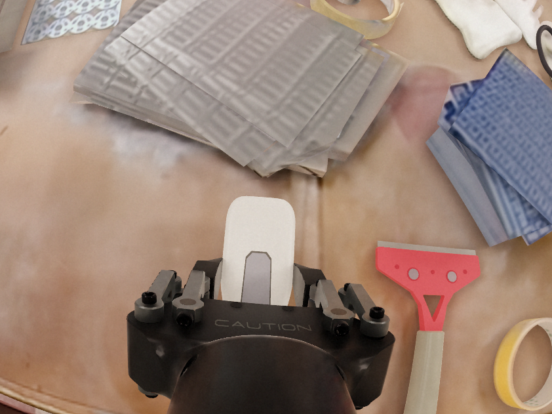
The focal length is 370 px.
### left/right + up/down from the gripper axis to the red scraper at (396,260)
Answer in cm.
right: 11.1, down: 1.4

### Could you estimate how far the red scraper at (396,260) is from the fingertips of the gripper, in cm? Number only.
12.0

